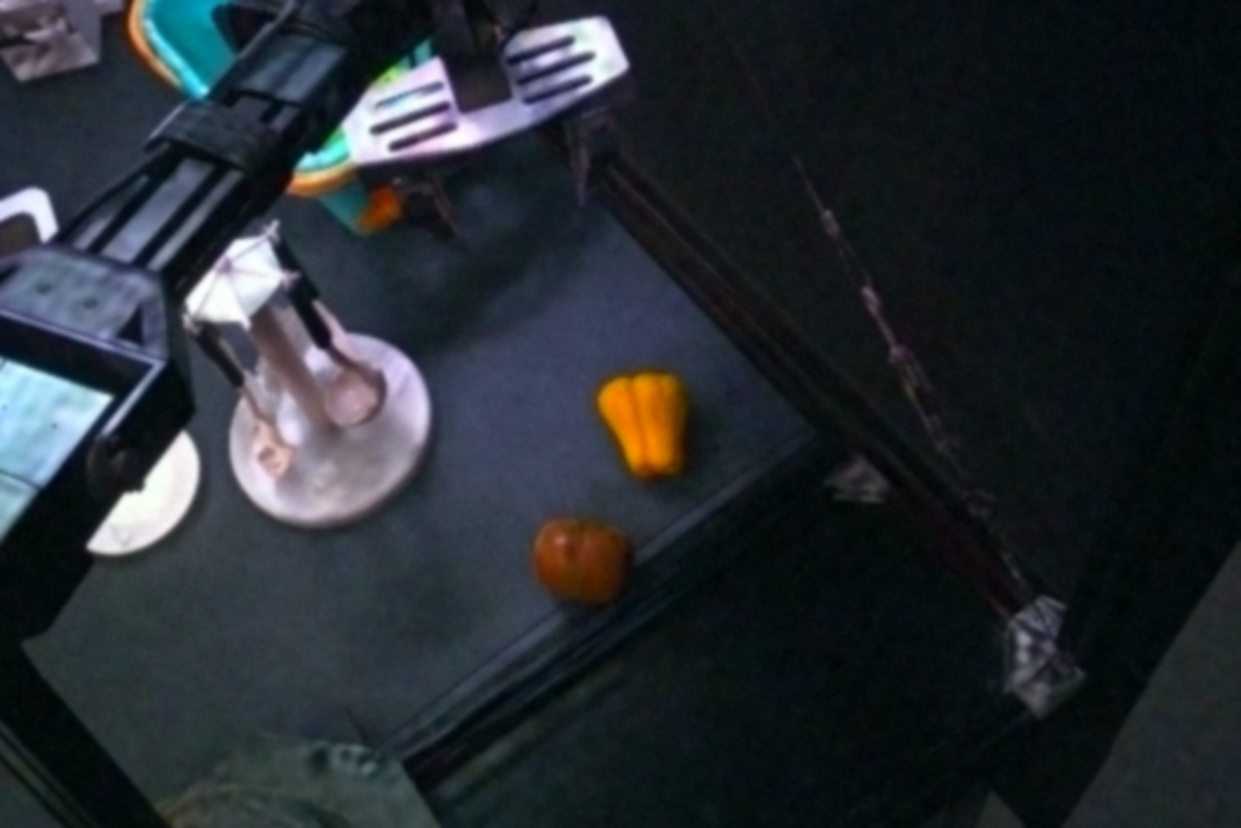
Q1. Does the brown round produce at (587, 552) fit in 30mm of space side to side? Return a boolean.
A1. false

